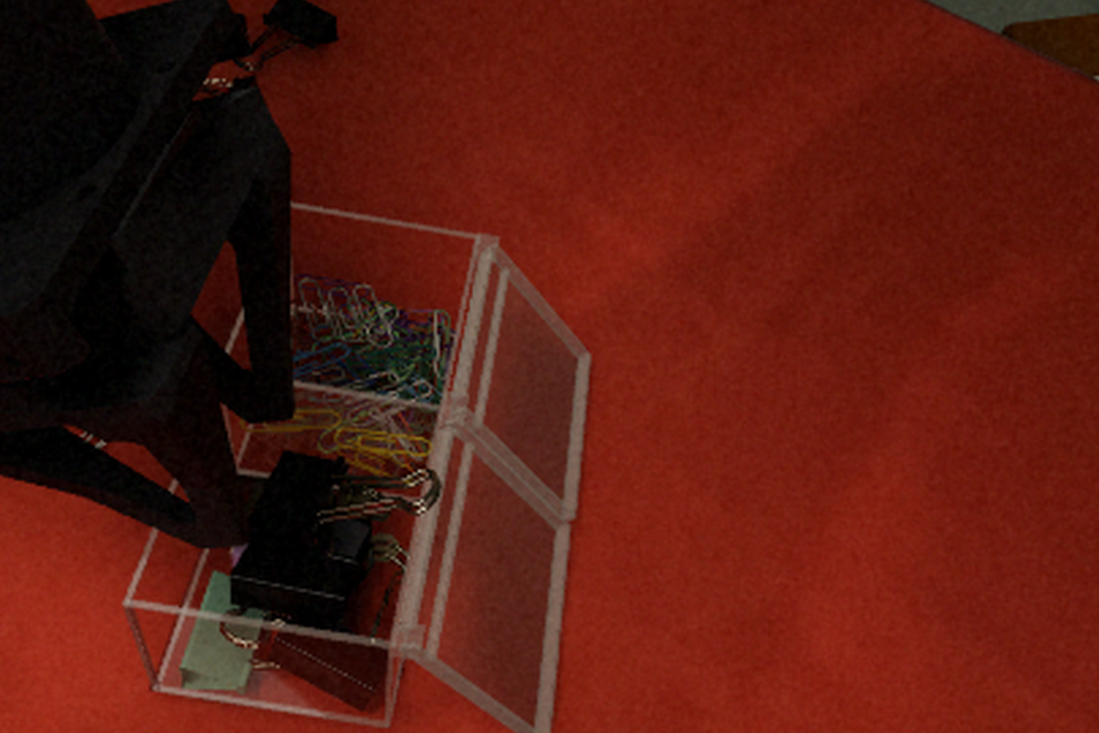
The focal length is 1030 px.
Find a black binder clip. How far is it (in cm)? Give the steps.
Pixel: (305, 585)
Endpoints: (242, 555), (352, 577)
Span in the image = sqrt((352 - 242)^2 + (577 - 555)^2) = 112 px
True span: about 3.1 cm
Depth = focal length * true span / span in the image = 1030 * 3.1 / 112 = 28.5 cm
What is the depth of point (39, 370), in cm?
16.6
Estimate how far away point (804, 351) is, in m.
0.411
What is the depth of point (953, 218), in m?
0.478
